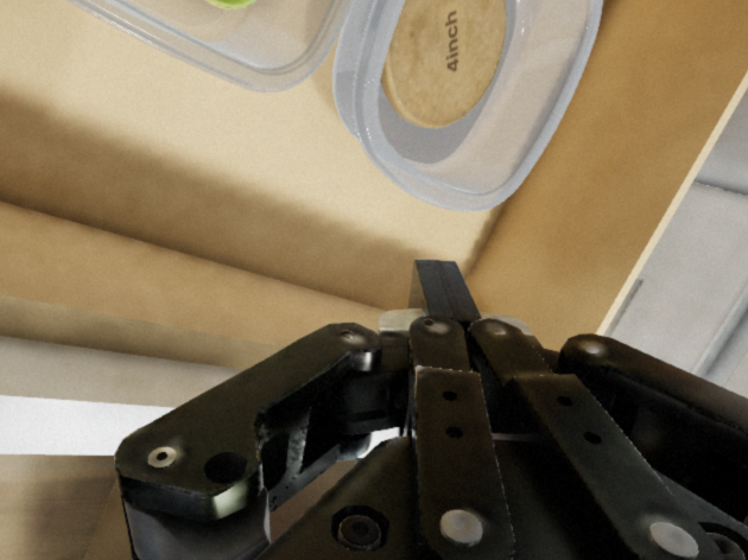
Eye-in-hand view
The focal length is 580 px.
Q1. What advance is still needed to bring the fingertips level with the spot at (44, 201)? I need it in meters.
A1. 0.111 m.

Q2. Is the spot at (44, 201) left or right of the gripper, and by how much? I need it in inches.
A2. Left by 6.4 in.

